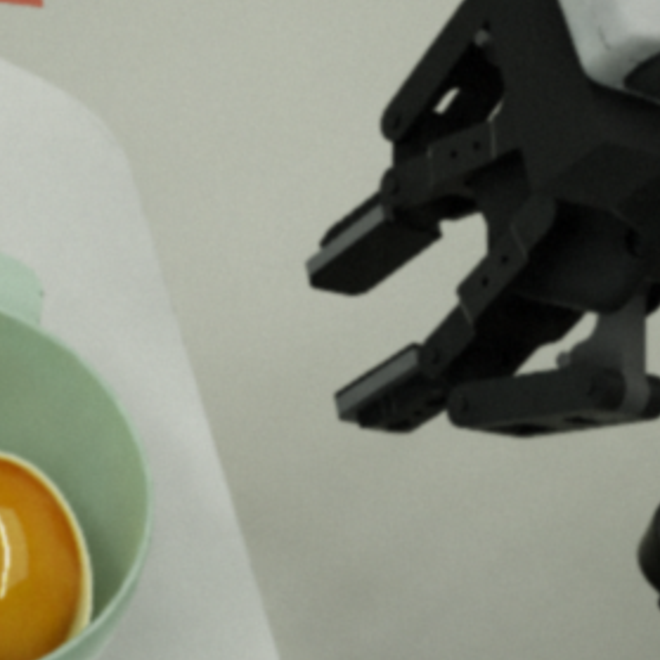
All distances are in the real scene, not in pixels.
Prompt: How far is the spot at (251, 72) to the spot at (211, 356)? Say it as you would aloud.
Response: Thirty-two centimetres.

Prompt: Depth estimate for the spot at (211, 356), please. Say it as you would aloud.
Response: Two hundred eleven centimetres.

Prompt: How much distance separates the camera from the spot at (334, 651)? Say it as you would aloud.
Response: One hundred ninety-five centimetres.

Prompt: Give me the range from the camera to the spot at (396, 467). Say it as you would aloud.
Response: Two hundred eight centimetres.

Prompt: Which is closer: the spot at (441, 65), the spot at (251, 72)?
Response: The spot at (441, 65).

Prompt: what is distance between the spot at (436, 22) and the spot at (334, 651)
Say it as you would aloud.
Response: Sixty-nine centimetres.

Prompt: What is the depth value of the spot at (436, 22)? Say it as you would aloud.
Response: Two hundred forty-five centimetres.

